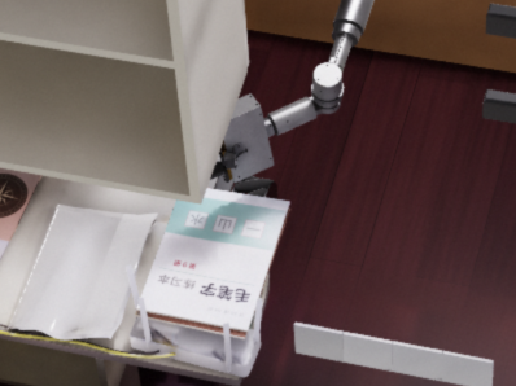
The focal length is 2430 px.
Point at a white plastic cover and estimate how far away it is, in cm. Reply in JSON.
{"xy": [82, 284], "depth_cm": 459.2}
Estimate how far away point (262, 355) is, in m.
5.367
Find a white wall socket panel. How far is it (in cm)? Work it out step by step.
Location: (390, 362)
Opposite edges: (294, 337), (492, 375)
Size in the image = √((492 − 294)² + (375 − 337)²) = 202 px
Real size ≈ 34.9 cm
Distance from the camera = focal length × real size ÷ size in the image = 2430 × 34.9 ÷ 202 = 419.8 cm
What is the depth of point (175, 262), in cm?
450.7
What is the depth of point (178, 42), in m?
3.677
